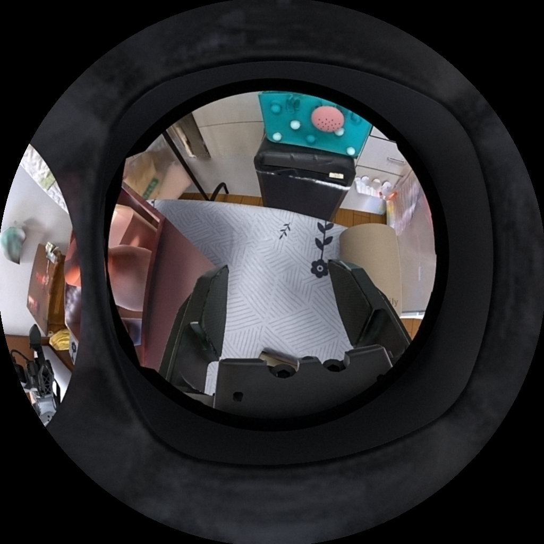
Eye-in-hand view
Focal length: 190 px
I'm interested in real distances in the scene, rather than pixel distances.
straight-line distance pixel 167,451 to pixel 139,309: 6.2 inches
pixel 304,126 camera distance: 16.3 inches
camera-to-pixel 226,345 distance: 9.2 inches
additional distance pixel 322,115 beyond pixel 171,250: 8.6 inches
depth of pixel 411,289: 29.0 inches
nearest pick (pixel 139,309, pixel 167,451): pixel 167,451
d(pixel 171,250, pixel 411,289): 38.2 inches
